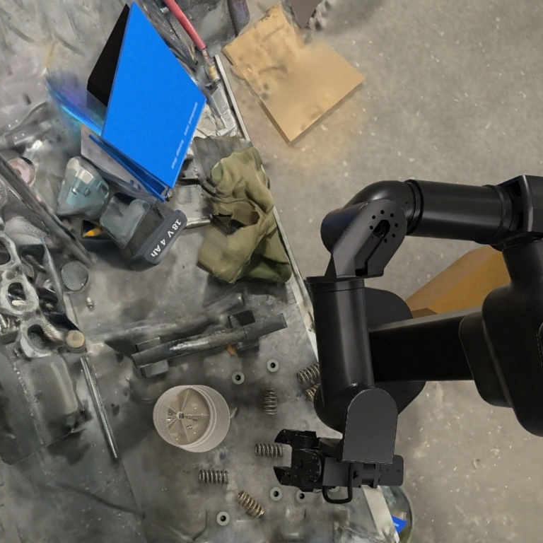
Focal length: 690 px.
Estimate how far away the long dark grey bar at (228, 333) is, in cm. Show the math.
Real size ~ 28.5 cm
Edge pixels: (133, 363), (284, 316)
Size in the image = sqrt((284 - 133)**2 + (363 - 316)**2) = 158 px
Distance from the camera = focal length * real size / size in the image = 690 * 28.5 / 158 = 124.5 cm
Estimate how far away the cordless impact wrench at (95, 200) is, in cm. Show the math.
Real size ~ 16.2 cm
Edge pixels: (62, 180), (137, 227)
Size in the image = sqrt((137 - 62)**2 + (227 - 180)**2) = 89 px
Distance from the camera = focal length * real size / size in the image = 690 * 16.2 / 89 = 125.6 cm
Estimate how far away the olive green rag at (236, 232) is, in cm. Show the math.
Real size ~ 23.6 cm
Edge pixels: (218, 161), (248, 278)
Size in the image = sqrt((248 - 218)**2 + (278 - 161)**2) = 121 px
Distance from the camera = focal length * real size / size in the image = 690 * 23.6 / 121 = 134.6 cm
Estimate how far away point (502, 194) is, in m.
1.04
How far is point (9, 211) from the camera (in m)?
1.32
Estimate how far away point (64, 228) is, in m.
1.29
